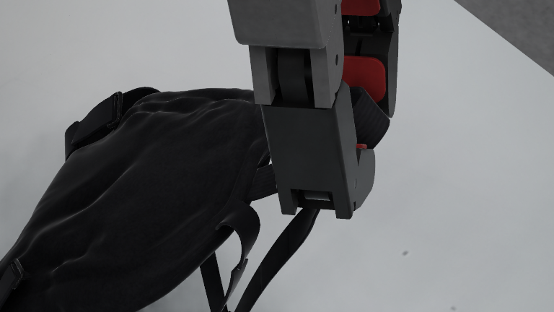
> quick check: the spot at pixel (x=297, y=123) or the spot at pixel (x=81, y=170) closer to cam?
the spot at pixel (x=297, y=123)
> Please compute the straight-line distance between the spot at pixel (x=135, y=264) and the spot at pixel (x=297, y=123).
0.21 m
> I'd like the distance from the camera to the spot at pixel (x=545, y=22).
2.56 m
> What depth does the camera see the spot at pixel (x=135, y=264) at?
1.09 m
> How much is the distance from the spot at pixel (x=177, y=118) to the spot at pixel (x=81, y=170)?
0.08 m
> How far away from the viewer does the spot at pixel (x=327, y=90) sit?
0.90 m
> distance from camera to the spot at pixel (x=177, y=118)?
1.19 m
